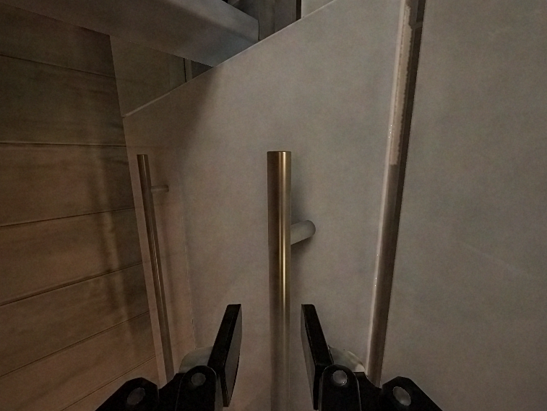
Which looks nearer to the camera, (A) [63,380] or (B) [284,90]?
(B) [284,90]

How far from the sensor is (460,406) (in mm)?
94

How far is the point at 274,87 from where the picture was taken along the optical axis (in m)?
0.137

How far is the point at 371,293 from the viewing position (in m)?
0.113

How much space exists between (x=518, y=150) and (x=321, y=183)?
0.074 metres

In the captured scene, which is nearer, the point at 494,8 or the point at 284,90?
the point at 494,8

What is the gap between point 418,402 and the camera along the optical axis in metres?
0.068

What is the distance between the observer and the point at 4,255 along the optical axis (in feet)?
1.844

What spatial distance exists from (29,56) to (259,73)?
0.760 meters

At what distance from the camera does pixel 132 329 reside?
80.3cm

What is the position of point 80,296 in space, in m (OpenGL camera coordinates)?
(-0.590, -0.277, -0.683)

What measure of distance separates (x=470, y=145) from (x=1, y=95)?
2.842 ft

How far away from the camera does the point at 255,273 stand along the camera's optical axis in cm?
18.3

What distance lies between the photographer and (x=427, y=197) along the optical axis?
91mm

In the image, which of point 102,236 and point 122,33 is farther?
point 102,236

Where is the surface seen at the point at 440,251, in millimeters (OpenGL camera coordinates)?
(68, -19, -91)

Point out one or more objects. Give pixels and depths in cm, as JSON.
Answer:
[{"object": "closed drawer", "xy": [175, 325], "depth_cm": 37.3}]

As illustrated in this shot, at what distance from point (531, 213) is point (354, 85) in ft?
0.264
